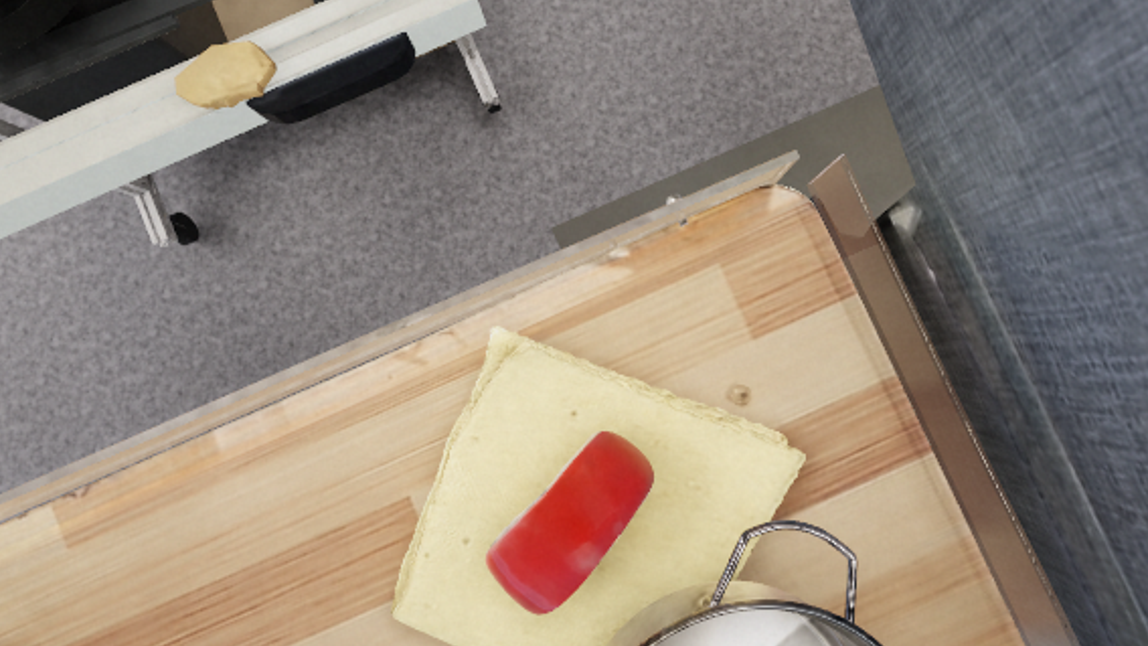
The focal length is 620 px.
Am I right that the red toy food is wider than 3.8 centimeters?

no

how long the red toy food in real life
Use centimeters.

Roughly 5.9 centimeters.

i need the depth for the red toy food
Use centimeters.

Its depth is about 17.9 centimeters.

